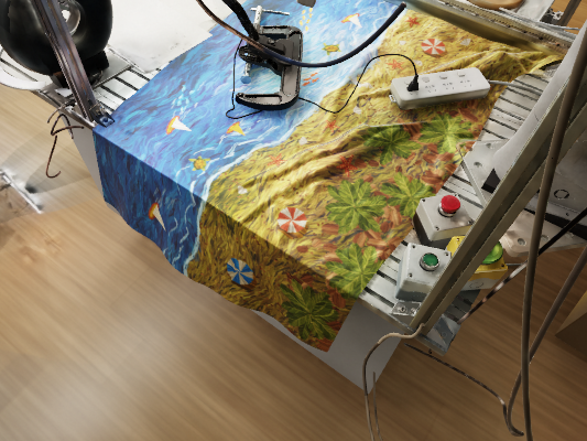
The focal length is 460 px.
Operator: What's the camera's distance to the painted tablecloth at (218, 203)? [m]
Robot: 0.864 metres
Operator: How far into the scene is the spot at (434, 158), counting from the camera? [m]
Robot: 0.950 metres
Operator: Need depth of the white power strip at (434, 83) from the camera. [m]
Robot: 1.035 metres
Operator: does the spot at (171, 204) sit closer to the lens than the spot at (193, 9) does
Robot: yep
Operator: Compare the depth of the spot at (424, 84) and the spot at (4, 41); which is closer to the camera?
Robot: the spot at (4, 41)
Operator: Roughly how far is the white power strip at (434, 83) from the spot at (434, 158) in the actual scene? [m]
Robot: 0.199 metres
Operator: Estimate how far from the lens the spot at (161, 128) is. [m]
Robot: 0.968 metres
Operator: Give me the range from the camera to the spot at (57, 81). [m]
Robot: 0.987 metres
